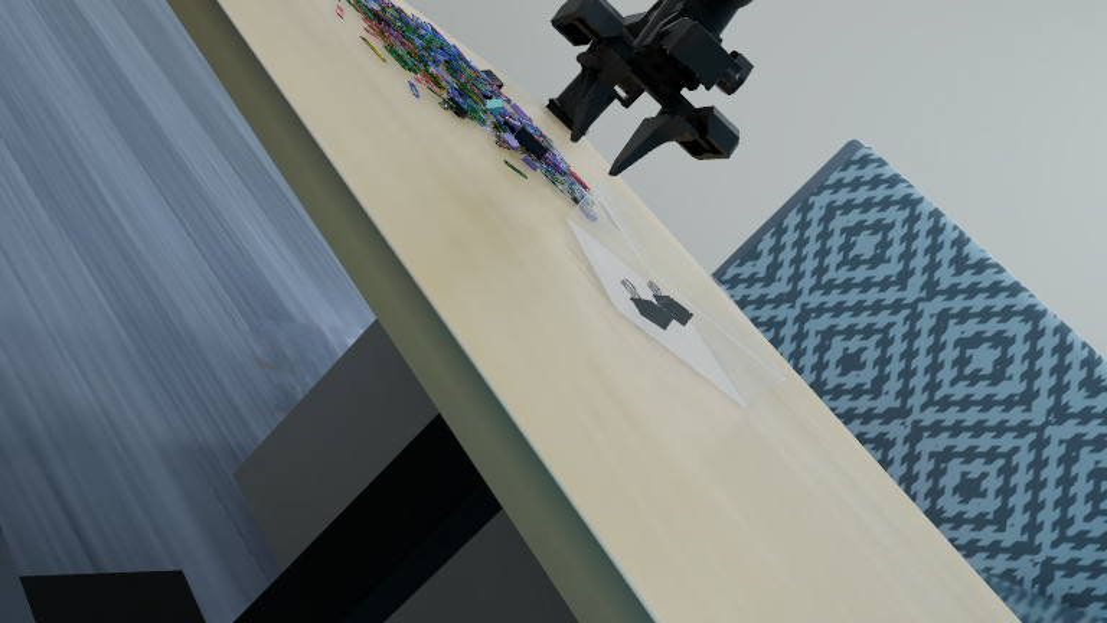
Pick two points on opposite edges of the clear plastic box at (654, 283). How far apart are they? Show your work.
True span ≈ 20.4 cm
Endpoints: (570, 212), (772, 384)
Apparent span = √((772 - 570)² + (384 - 212)²) = 265 px
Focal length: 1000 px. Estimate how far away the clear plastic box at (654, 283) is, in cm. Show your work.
Depth = focal length × true span / apparent span = 1000 × 20.4 / 265 = 77.0 cm
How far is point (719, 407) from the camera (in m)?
0.703
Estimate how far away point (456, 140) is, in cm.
72.0
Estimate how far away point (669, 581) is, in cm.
39.0
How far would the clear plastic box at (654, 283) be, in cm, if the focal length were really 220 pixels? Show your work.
Depth = focal length × true span / apparent span = 220 × 20.4 / 265 = 16.9 cm
